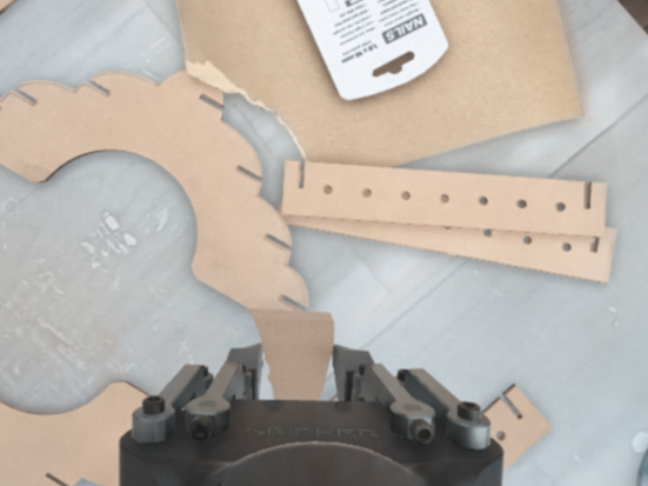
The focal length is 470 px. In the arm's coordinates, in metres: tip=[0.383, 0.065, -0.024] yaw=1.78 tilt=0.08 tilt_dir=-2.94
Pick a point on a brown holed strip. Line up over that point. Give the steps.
Brown holed strip: pixel (502, 250)
Spot straight below the gripper: (293, 332)
Error right in the image ~ 0.128 m
Error up in the image ~ 0.052 m
Image right, in the arm's axes = (cos(yaw), sin(yaw)) = (cos(1.78), sin(1.78)) = (-0.208, 0.978)
Image up, in the arm's axes = (-sin(yaw), cos(yaw)) = (-0.978, -0.208)
Move = error right * image right + error up * image up = 0.128 * (-0.208, 0.978) + 0.052 * (-0.978, -0.208) = (-0.077, 0.114) m
Goal = tip + move = (0.383, 0.065) + (-0.077, 0.114) = (0.306, 0.179) m
Distance to move = sqrt((-0.077)**2 + 0.114**2) = 0.138 m
Lined up before moving (within 0.02 m)? 0.138 >= 0.02, so no
